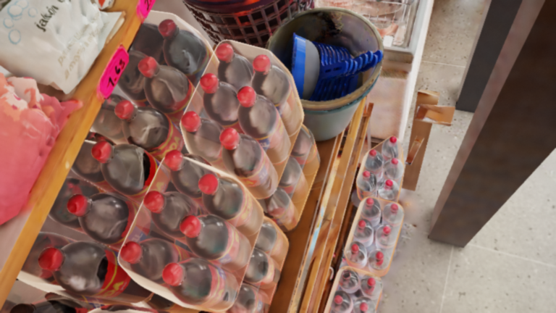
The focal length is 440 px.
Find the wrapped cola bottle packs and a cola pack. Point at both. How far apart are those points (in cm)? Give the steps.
Wrapped cola bottle packs: at (258, 88), depth ≈ 69.6 cm
Cola pack: at (206, 205), depth ≈ 63.8 cm
Gap in the image plane ≈ 19.0 cm
Depth gap = 69.6 - 63.8 = 5.8 cm
Total distance = √(gap in the image plane² + depth gap²) = √(19.0² + 5.8²) = 19.9 cm
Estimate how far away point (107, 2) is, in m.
0.552
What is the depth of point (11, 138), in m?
0.457
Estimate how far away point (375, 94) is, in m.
1.676
